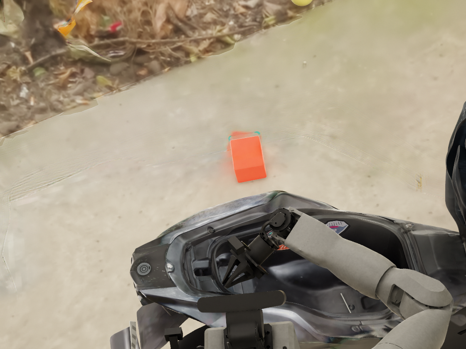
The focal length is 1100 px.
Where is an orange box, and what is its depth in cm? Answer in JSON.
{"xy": [253, 159], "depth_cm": 415.2}
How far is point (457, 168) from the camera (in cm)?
281.7
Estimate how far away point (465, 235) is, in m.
3.132
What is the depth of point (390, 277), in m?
2.624
